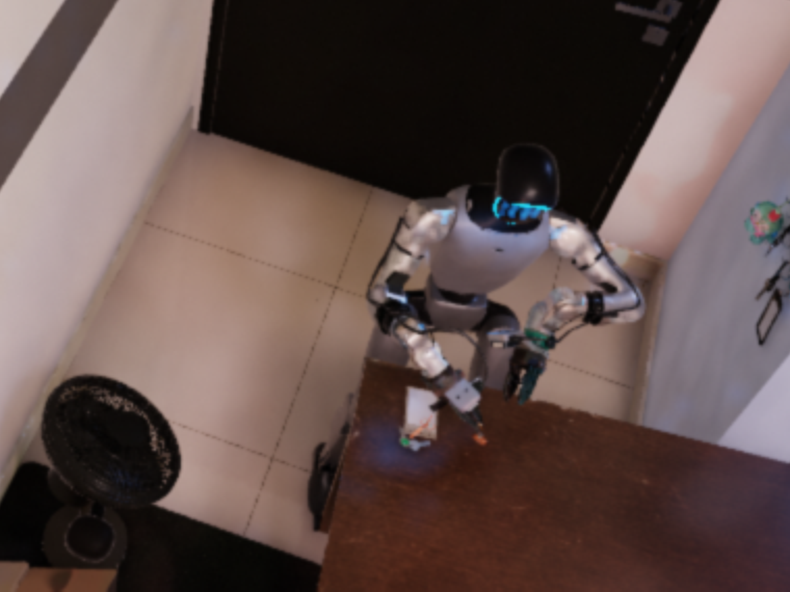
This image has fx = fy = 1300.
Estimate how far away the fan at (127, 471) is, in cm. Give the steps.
Actual span ~ 30.0 cm
Edges: (48, 471), (180, 471)
Apparent span = 180 - 48 = 132 px
Depth = focal length * actual span / apparent span = 1300 * 30.0 / 132 = 295.5 cm
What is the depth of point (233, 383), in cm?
355.1
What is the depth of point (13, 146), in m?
2.475
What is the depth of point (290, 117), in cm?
394.0
